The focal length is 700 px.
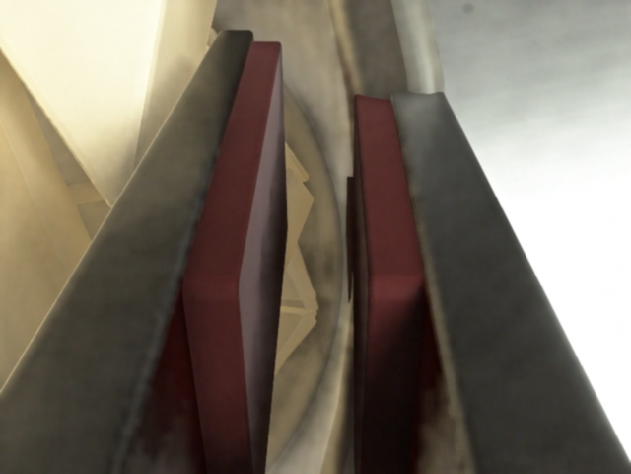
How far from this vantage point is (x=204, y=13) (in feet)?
0.281

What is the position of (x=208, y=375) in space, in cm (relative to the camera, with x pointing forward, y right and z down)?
(4.1, -0.6, 0.8)

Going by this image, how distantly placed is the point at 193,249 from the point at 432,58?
29 millimetres

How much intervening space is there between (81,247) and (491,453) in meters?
0.068

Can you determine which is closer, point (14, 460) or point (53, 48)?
point (14, 460)

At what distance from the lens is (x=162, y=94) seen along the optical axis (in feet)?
0.248

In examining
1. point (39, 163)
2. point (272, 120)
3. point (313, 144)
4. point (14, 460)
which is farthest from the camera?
point (313, 144)

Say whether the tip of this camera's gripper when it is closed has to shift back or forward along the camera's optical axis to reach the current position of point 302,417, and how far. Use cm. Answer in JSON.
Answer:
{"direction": "forward", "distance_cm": 8.3}

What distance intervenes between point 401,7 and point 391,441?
35 millimetres

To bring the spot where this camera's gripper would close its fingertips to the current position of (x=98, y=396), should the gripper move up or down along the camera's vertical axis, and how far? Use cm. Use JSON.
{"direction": "down", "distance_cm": 1.7}

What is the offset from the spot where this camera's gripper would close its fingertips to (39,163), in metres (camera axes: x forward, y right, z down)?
(0.005, -0.033, 0.002)

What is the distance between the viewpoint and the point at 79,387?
0.030 m

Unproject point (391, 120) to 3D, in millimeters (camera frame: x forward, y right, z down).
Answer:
(54, 6, -9)

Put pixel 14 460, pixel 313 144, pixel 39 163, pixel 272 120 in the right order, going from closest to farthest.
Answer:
pixel 14 460 → pixel 272 120 → pixel 39 163 → pixel 313 144

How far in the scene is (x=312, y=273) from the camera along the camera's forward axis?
0.547 feet

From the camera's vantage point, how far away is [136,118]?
0.234ft

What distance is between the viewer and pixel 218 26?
171mm

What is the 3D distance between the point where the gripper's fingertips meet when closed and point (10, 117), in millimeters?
35

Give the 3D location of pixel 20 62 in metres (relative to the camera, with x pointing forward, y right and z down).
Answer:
(0.072, -0.031, -0.018)

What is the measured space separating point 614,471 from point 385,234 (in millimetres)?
19

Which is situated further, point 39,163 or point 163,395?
point 39,163

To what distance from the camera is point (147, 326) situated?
33mm

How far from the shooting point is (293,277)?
0.115 m

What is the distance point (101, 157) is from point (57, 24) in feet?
0.046

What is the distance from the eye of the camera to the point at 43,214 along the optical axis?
0.077 m
